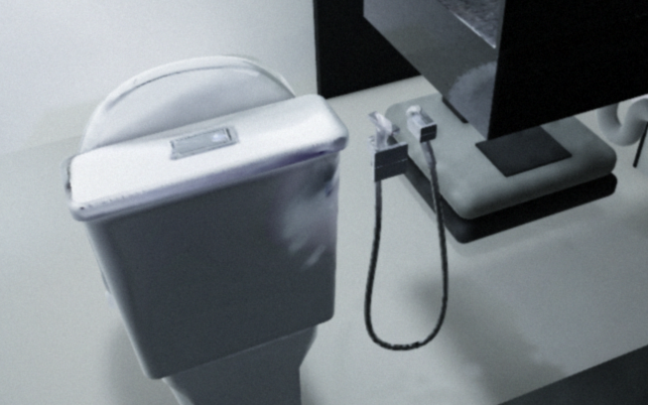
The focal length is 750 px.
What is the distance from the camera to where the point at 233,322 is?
1162 mm

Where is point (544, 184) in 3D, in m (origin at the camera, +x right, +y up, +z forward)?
(0.554, 0.046, 1.898)

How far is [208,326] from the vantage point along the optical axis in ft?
3.757

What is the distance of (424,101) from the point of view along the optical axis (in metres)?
2.144

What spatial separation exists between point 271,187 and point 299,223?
0.090 metres

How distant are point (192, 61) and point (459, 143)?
1132mm

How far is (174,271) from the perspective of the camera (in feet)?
3.433

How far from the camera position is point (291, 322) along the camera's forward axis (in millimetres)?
1217

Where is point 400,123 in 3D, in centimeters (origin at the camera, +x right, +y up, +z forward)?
(21.2, 21.9, 208.8)

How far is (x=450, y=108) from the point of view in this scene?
6.897 feet

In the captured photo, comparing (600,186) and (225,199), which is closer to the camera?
(225,199)

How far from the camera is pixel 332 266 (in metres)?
1.176

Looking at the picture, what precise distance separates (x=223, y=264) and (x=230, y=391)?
0.350 m

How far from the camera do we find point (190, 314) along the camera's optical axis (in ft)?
3.650

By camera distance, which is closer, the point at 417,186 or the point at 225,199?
the point at 225,199

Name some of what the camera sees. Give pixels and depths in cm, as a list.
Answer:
- wall valve (386, 161): 106.0 cm
- white toilet (221, 288): 110.5 cm

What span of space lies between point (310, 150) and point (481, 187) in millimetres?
953

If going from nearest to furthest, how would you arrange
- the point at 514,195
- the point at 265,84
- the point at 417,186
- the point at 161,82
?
the point at 161,82 → the point at 265,84 → the point at 514,195 → the point at 417,186
